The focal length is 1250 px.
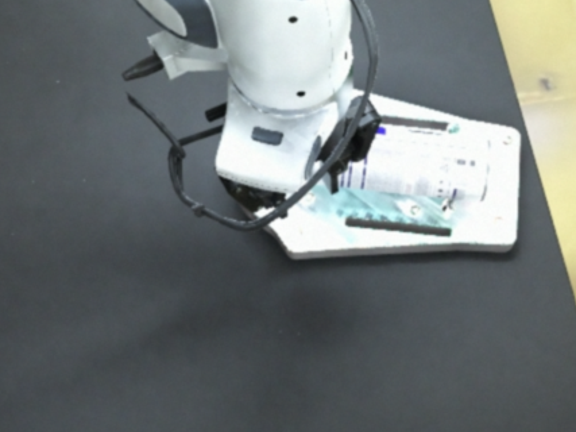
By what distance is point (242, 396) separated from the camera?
1.130 meters

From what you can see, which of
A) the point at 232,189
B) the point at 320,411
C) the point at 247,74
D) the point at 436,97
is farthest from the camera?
the point at 436,97

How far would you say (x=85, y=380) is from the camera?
113.5cm

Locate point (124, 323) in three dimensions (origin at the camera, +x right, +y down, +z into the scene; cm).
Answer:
(-14.9, 9.8, 115.6)

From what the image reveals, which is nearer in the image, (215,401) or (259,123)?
(259,123)

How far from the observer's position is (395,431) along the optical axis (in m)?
1.119

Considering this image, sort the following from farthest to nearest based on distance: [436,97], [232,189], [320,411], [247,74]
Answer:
[436,97] > [320,411] > [232,189] > [247,74]

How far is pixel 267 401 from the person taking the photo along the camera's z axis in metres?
1.129

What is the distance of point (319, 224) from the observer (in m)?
1.176

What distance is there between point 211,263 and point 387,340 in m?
0.180

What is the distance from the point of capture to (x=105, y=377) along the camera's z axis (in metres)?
1.136

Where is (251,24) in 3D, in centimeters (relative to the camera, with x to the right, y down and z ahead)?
(-2.3, -11.9, 77.8)

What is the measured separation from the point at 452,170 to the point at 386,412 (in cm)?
22.6

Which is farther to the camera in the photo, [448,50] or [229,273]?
[448,50]

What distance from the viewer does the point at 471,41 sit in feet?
4.211

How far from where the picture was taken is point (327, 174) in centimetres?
105.8

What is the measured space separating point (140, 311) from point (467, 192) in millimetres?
320

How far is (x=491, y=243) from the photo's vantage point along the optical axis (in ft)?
3.843

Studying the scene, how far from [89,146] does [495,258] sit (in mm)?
407

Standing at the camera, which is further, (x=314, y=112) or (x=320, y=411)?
(x=320, y=411)

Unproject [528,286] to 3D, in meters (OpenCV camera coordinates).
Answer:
(0.226, 0.067, 1.176)

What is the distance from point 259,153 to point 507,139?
1.377 feet

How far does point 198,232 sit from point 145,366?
13.8 centimetres
